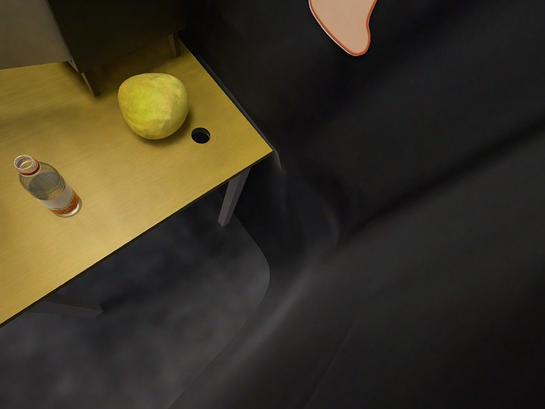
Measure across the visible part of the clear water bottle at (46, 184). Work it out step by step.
Real size ≈ 7.0 cm
Endpoints: (35, 198), (58, 172)
Apparent size = √((58 − 35)² + (198 − 172)²) = 35 px
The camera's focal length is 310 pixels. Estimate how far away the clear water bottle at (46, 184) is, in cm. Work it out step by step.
Depth = focal length × real size ÷ apparent size = 310 × 7.0 ÷ 35 = 62.0 cm
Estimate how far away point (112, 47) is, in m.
0.736
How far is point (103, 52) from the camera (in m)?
0.730
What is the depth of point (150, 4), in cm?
72.2
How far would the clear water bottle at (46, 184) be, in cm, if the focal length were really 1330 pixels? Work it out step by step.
Depth = focal length × real size ÷ apparent size = 1330 × 7.0 ÷ 35 = 266.0 cm
